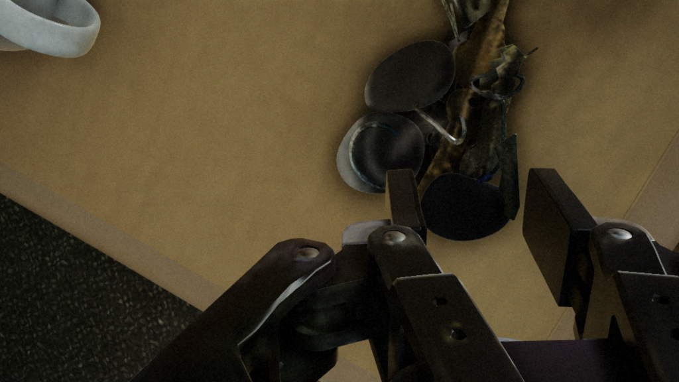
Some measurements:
what depth is the spot at (160, 7) at
Round it.
Around 0.27 m
Based on this photo, what's the distance between the spot at (546, 95) and the spot at (179, 247)? Round it.
Around 0.18 m
In this picture, how far from the camera is the spot at (179, 247)? Round it.
Around 0.29 m
Farther one, the spot at (530, 119) or the spot at (126, 95)?
The spot at (126, 95)
Find the distance between the spot at (276, 225) and the camera. Round it.
Around 0.27 m
